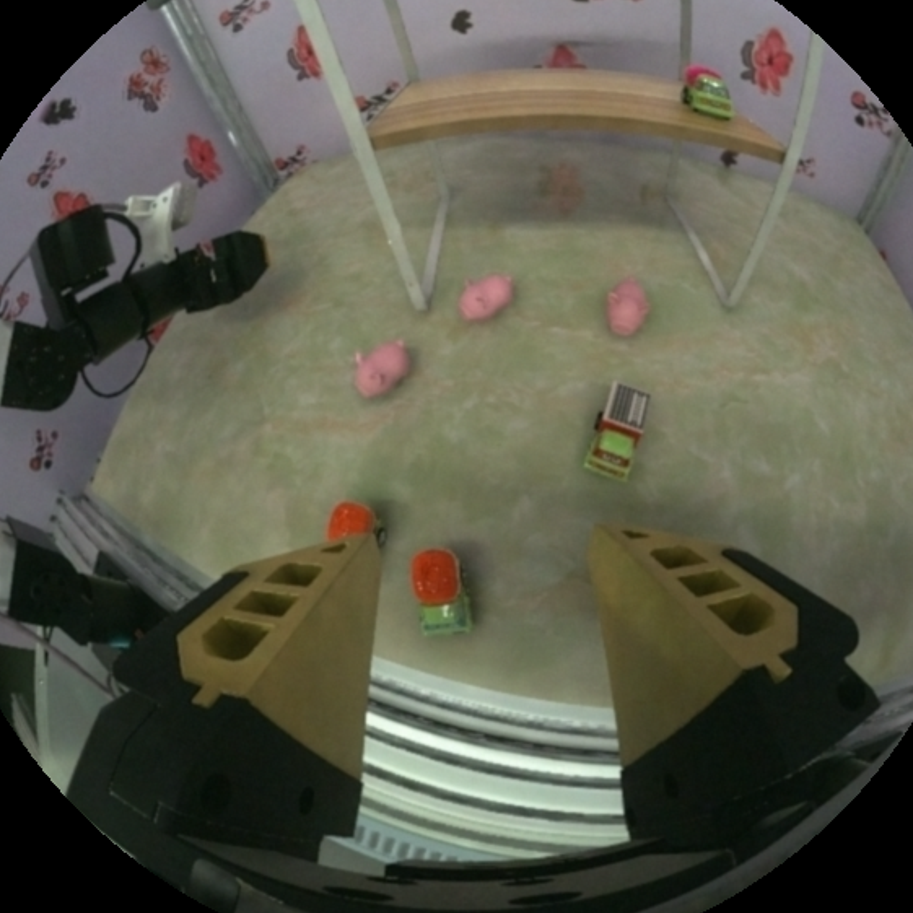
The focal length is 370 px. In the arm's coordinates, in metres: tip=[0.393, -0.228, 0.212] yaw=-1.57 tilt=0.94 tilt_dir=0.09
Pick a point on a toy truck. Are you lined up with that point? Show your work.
Toy truck: pixel (445, 606)
Spot straight below the gripper: (507, 575)
Gap right in the image ≈ -0.032 m
Gap up in the image ≈ -0.017 m
Image right, in the arm's axes = (cos(yaw), sin(yaw)) = (cos(-1.57), sin(-1.57)) = (0.001, -1.000)
Image up, in the arm's axes = (-sin(yaw), cos(yaw)) = (1.000, 0.001)
Move = gap right × image right + gap up × image up = -0.032 × (0.001, -1.000) + (-0.017) × (1.000, 0.001) = (-0.017, 0.032) m
Goal = tip + move = (0.393, -0.228) + (-0.017, 0.032) = (0.376, -0.196) m
Length of the move = √((-0.017)² + 0.032²) = 0.036 m
Lined up (within 0.02 m)? 0.036 ≥ 0.02, so no
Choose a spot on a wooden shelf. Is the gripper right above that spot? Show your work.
Wooden shelf: pixel (427, 106)
Spot straight below the gripper: (507, 575)
Gap right in the image ≈ -0.020 m
Gap up in the image ≈ 0.275 m
Image right, in the arm's axes = (cos(yaw), sin(yaw)) = (cos(-1.57), sin(-1.57)) = (0.001, -1.000)
Image up, in the arm's axes = (-sin(yaw), cos(yaw)) = (1.000, 0.001)
Move = gap right × image right + gap up × image up = -0.020 × (0.001, -1.000) + 0.275 × (1.000, 0.001) = (0.275, 0.020) m
Goal = tip + move = (0.393, -0.228) + (0.275, 0.020) = (0.668, -0.208) m
Length of the move = √(0.275² + 0.020²) = 0.276 m
Lined up (within 0.02 m)? 0.276 ≥ 0.02, so no
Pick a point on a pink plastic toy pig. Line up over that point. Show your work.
Pink plastic toy pig: pixel (380, 378)
Spot straight below the gripper: (507, 575)
Gap right in the image ≈ -0.079 m
Gap up in the image ≈ 0.133 m
Image right, in the arm's axes = (cos(yaw), sin(yaw)) = (cos(-1.57), sin(-1.57)) = (0.001, -1.000)
Image up, in the arm's axes = (-sin(yaw), cos(yaw)) = (1.000, 0.001)
Move = gap right × image right + gap up × image up = -0.079 × (0.001, -1.000) + 0.133 × (1.000, 0.001) = (0.133, 0.079) m
Goal = tip + move = (0.393, -0.228) + (0.133, 0.079) = (0.526, -0.149) m
Length of the move = √(0.133² + 0.079²) = 0.155 m
Lined up before moving (within 0.02 m)? 0.155 ≥ 0.02, so no
